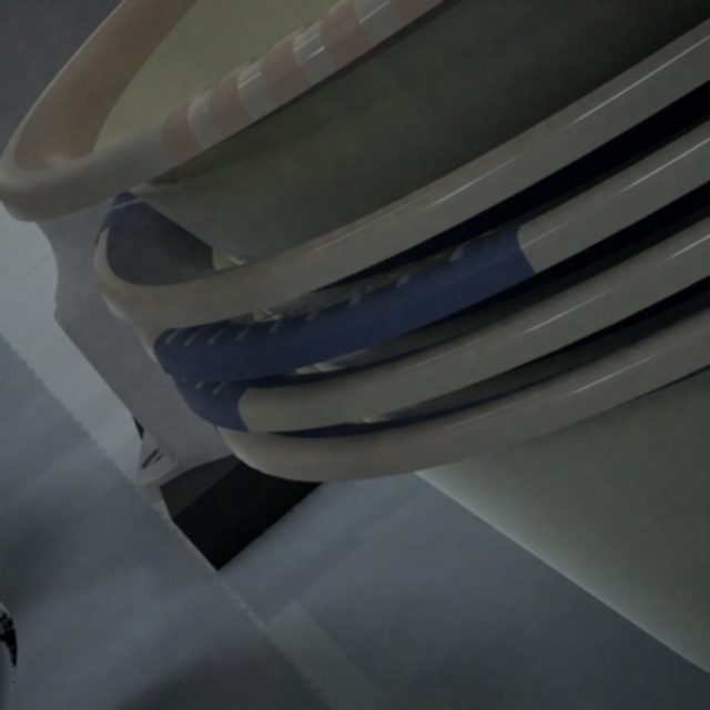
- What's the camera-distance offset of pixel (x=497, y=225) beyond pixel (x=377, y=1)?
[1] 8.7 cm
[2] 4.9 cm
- [2] 4.9 cm
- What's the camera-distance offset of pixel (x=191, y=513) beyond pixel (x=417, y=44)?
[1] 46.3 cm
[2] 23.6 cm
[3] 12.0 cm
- [1] 46.3 cm
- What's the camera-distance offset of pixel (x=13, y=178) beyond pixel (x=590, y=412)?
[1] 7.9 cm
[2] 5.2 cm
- [1] 7.9 cm
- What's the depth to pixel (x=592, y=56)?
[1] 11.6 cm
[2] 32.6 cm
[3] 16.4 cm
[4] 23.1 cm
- [2] 32.6 cm
